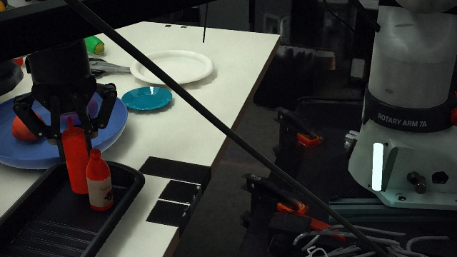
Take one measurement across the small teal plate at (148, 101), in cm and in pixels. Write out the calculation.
Actual span ≈ 9.8 cm
Opposite edges: (121, 98), (172, 98)
Span in the image = 172 − 121 = 51 px
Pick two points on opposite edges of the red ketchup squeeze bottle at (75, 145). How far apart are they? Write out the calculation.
Actual span ≈ 11.7 cm
Opposite edges: (70, 117), (84, 194)
Span in the image = √((84 − 70)² + (194 − 117)²) = 78 px
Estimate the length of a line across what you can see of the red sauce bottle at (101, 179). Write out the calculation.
Actual span ≈ 3.2 cm
Opposite edges: (87, 181), (110, 178)
Span in the image = √((110 − 87)² + (181 − 178)²) = 23 px
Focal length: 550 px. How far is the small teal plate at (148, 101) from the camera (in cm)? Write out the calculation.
Depth = focal length × actual span / span in the image = 550 × 9.8 / 51 = 105.7 cm
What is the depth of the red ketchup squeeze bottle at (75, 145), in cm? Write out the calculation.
Depth = focal length × actual span / span in the image = 550 × 11.7 / 78 = 82.5 cm
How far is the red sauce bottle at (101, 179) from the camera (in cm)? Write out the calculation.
Depth = focal length × actual span / span in the image = 550 × 3.2 / 23 = 76.5 cm
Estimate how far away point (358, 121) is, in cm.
108.4
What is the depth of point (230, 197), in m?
2.063
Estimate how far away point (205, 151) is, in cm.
91.9
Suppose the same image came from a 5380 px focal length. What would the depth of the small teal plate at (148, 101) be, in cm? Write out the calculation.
Depth = focal length × actual span / span in the image = 5380 × 9.8 / 51 = 1033.8 cm
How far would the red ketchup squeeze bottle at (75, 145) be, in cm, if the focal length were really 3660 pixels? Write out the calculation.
Depth = focal length × actual span / span in the image = 3660 × 11.7 / 78 = 549.0 cm
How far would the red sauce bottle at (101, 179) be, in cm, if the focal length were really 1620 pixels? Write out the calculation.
Depth = focal length × actual span / span in the image = 1620 × 3.2 / 23 = 225.4 cm
